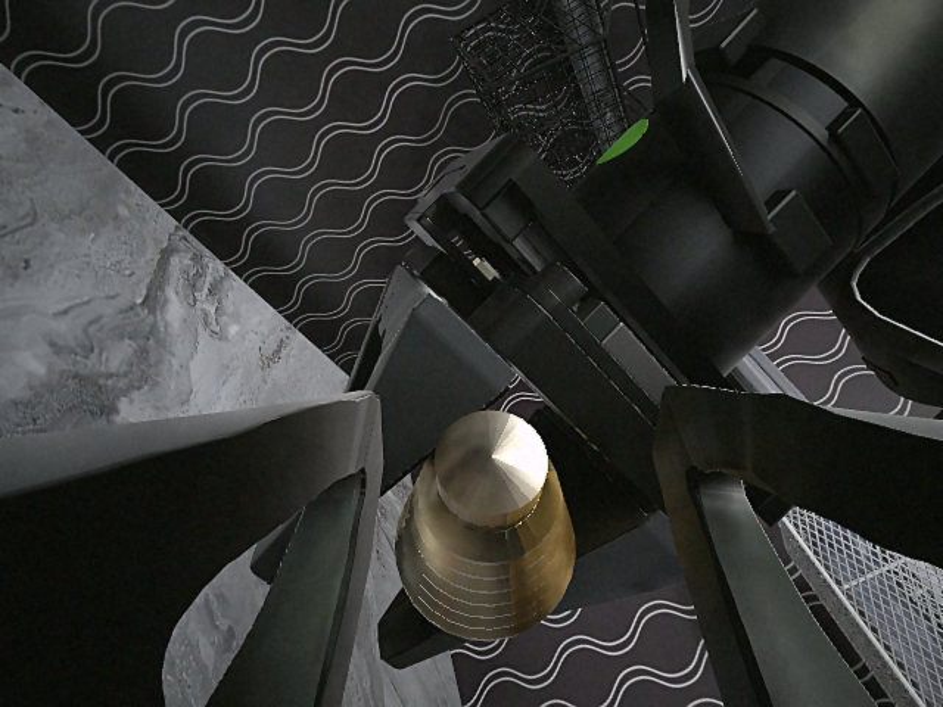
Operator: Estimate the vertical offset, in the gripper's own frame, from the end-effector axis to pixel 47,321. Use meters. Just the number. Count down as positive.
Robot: 0.046
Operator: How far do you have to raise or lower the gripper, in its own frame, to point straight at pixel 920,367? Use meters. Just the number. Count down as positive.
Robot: 0.016
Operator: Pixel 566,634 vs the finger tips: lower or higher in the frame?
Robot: lower
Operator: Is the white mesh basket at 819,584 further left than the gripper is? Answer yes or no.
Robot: no
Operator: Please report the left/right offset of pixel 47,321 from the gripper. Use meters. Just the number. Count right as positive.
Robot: -0.231
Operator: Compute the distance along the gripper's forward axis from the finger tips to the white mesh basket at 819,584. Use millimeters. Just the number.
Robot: 229
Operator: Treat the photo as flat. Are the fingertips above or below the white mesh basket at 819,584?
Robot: above
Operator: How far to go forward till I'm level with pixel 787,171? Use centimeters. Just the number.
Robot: 3.4
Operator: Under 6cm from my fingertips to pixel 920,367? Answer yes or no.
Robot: no
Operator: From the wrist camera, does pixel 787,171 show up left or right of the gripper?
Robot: right
